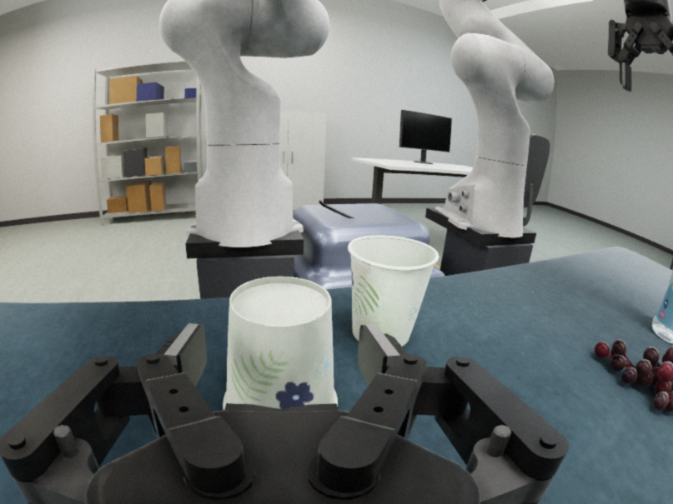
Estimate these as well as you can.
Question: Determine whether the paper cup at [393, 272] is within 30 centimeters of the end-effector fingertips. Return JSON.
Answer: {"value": true}

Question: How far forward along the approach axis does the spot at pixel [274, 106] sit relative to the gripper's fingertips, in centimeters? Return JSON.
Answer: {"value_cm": 29.7}

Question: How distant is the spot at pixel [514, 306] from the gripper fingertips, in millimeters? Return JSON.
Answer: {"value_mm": 313}

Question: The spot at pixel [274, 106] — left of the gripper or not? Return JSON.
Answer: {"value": true}

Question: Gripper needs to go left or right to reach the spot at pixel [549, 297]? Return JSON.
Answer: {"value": "right"}

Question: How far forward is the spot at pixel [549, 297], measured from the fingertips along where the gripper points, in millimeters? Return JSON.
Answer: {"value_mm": 162}

